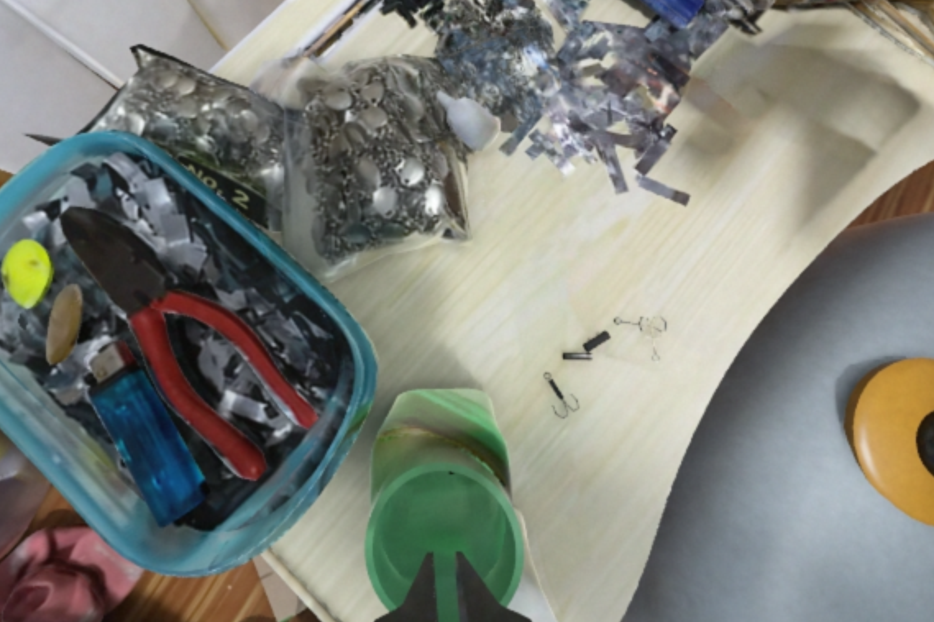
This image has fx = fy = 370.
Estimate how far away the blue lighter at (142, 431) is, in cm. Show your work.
True size ≈ 8.3 cm
Endpoints: (97, 349), (187, 512)
Apparent size = √((187 - 97)² + (512 - 349)²) = 186 px
Distance from the camera = focal length × true size / apparent size = 370 × 8.3 / 186 = 16.5 cm
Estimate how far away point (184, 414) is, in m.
0.164
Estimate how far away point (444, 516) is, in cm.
17.3
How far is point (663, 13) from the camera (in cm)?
24.7
